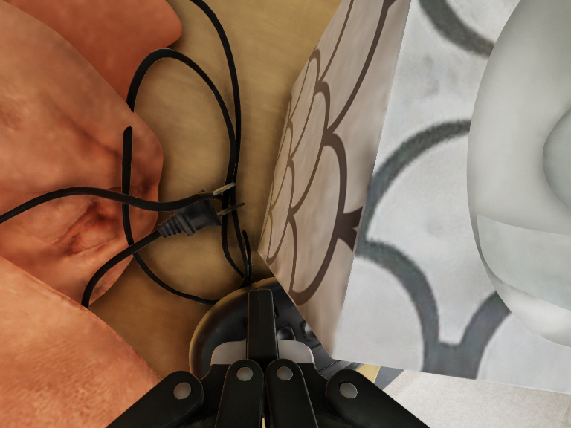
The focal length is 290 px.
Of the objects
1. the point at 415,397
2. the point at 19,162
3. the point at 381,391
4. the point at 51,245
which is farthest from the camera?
the point at 415,397

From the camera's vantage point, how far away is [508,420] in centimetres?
118.5

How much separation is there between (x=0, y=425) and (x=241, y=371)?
0.098 metres

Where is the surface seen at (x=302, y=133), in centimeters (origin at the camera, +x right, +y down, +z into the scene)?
(0.6, -3.5, 12.4)

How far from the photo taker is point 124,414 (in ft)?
0.240

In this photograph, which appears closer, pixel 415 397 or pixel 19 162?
pixel 19 162

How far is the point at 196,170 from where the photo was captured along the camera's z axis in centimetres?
17.4

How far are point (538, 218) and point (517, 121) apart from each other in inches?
0.90

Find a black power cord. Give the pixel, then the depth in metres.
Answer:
(204, 215), 0.153 metres

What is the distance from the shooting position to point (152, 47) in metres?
0.155

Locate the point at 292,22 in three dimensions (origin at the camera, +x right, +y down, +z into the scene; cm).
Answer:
(0.3, -12.1, 18.2)

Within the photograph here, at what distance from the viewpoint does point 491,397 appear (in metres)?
1.167

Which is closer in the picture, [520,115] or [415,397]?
[520,115]

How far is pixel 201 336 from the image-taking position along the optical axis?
147mm

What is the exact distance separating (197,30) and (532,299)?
19.9 cm

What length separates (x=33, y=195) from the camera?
4.69 inches

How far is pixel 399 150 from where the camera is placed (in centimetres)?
5.8
